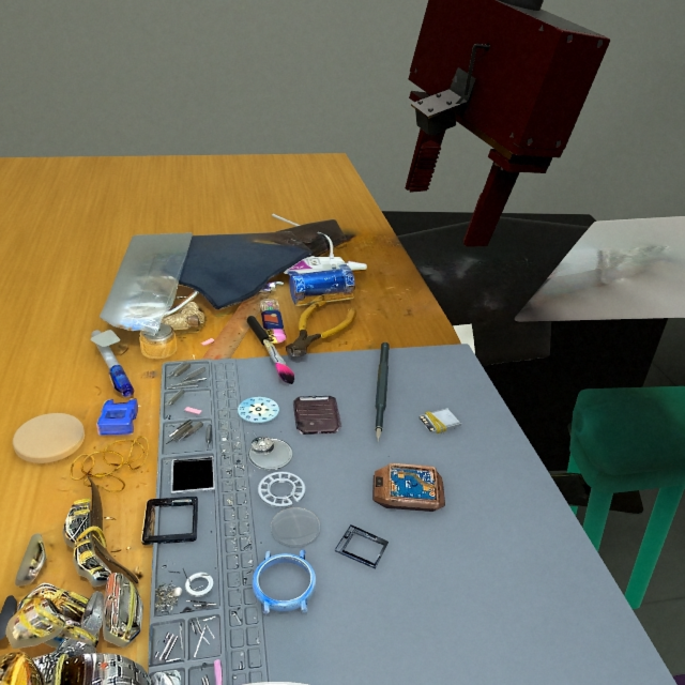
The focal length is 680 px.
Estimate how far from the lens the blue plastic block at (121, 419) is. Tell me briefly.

Close to 57.3 cm.

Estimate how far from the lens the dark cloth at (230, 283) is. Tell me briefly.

Close to 75.9 cm.

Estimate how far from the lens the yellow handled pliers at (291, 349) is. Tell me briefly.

Close to 67.4 cm.

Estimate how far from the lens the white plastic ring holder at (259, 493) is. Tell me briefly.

Close to 51.9 cm.

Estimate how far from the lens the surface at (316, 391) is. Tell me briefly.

Close to 63.5 cm.

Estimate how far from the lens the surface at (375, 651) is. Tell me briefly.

Close to 41.8 cm.

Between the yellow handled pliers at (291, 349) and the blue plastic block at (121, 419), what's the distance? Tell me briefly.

Around 17.9 cm, point to point.

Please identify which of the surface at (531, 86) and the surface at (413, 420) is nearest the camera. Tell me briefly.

The surface at (531, 86) is nearer.

